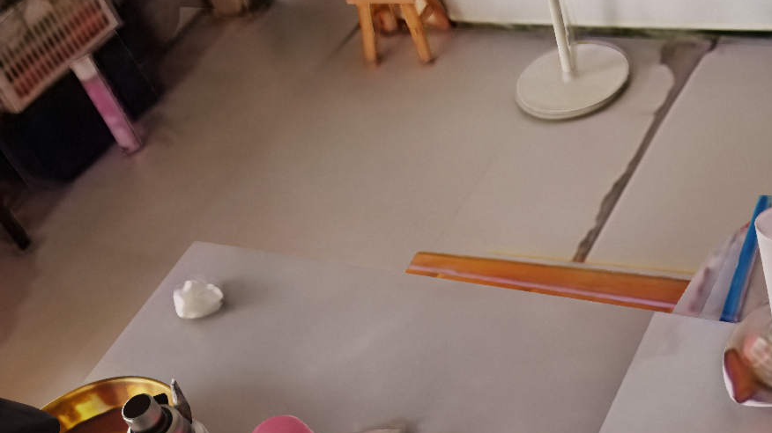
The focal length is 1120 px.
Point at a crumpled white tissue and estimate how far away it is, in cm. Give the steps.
Location: (196, 302)
Edges: (173, 299), (222, 299)
Size in pixels = 222 - 173 = 49 px
Actual size: about 7.4 cm
Depth = focal length * actual size / size in pixels = 1120 * 7.4 / 49 = 169.1 cm
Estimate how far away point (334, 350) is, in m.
1.579
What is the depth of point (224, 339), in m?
1.663
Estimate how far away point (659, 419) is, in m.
1.337
